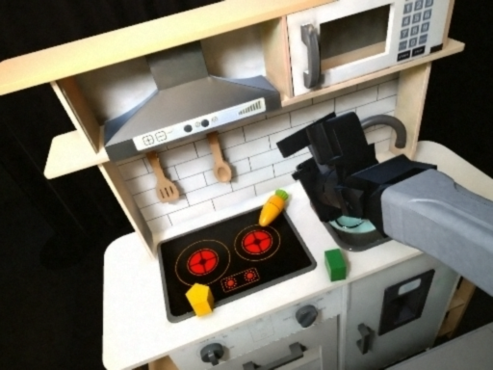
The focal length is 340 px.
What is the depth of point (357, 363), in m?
0.860
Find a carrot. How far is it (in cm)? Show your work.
Location: (266, 220)
Edges: (260, 223), (275, 205)
Size in pixels = √((275 - 260)² + (223 - 205)²) = 23 px
Real size ≈ 4.8 cm
Distance = focal length × real size / size in pixels = 340 × 4.8 / 23 = 71.0 cm
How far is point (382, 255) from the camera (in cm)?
61.0
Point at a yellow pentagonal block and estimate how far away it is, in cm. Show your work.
Location: (197, 302)
Edges: (194, 285), (208, 313)
Size in pixels = √((208 - 194)² + (313 - 285)²) = 31 px
Real size ≈ 5.4 cm
Distance = focal length × real size / size in pixels = 340 × 5.4 / 31 = 59.2 cm
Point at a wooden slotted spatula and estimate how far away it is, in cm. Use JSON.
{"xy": [158, 172], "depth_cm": 64.2}
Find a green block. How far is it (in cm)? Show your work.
Location: (332, 260)
Edges: (330, 249), (340, 280)
Size in pixels = √((340 - 330)² + (280 - 249)²) = 33 px
Real size ≈ 5.4 cm
Distance = focal length × real size / size in pixels = 340 × 5.4 / 33 = 55.6 cm
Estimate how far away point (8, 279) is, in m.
1.482
